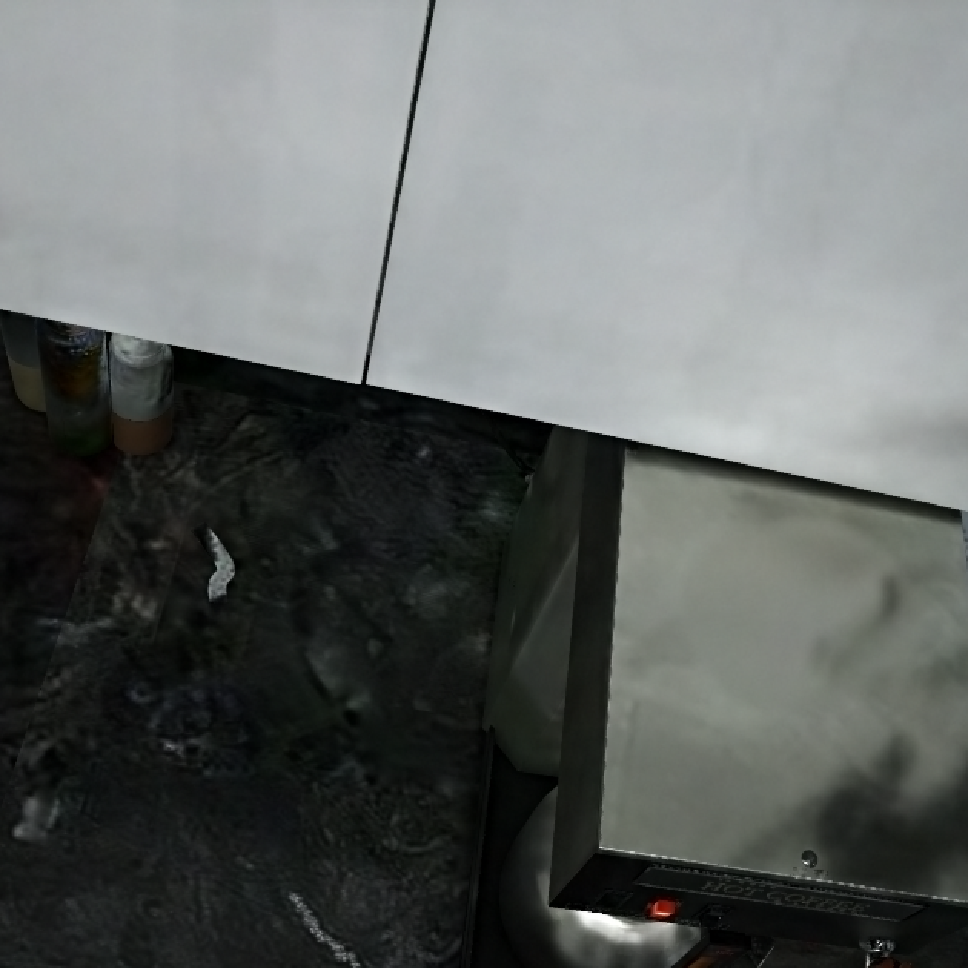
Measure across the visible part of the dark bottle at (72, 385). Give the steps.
True size ≈ 5.3 cm
Endpoints: (43, 388), (108, 382)
Size in pixels = √((108 − 43)² + (388 − 382)²) = 65 px
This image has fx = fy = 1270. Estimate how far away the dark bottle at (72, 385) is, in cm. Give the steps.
Distance from the camera = focal length × true size ÷ size in pixels = 1270 × 5.3 ÷ 65 = 103.6 cm
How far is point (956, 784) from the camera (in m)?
0.683
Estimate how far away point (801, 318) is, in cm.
64.2
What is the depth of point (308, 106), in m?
0.547
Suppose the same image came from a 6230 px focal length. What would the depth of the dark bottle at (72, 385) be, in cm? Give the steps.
Distance from the camera = focal length × true size ÷ size in pixels = 6230 × 5.3 ÷ 65 = 508.0 cm
